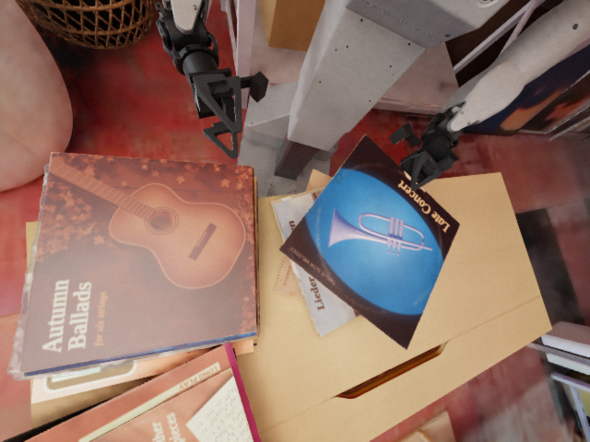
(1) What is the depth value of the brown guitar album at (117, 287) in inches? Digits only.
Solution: 12.1
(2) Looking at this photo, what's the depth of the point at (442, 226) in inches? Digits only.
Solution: 17.7
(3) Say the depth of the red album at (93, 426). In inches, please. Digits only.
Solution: 10.7
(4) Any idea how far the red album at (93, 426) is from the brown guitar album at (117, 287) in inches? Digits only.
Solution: 7.2
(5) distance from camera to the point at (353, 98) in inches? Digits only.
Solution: 19.3
